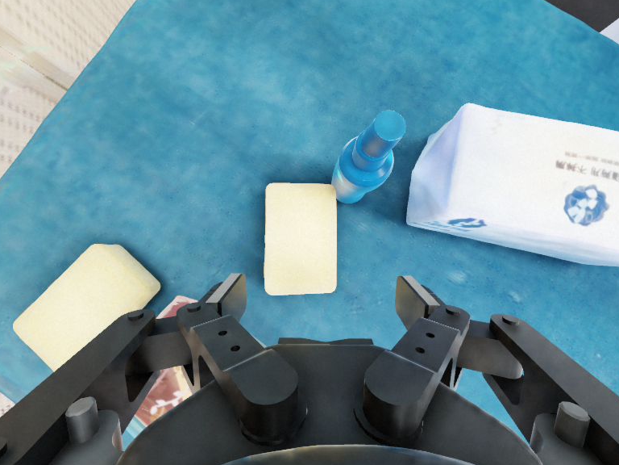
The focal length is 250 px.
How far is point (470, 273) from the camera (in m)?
0.28
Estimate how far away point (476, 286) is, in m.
0.28
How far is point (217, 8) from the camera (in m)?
0.30
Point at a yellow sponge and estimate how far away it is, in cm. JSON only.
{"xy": [299, 263], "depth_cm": 24.7}
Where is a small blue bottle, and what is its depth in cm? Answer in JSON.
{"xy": [360, 173], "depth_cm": 18.3}
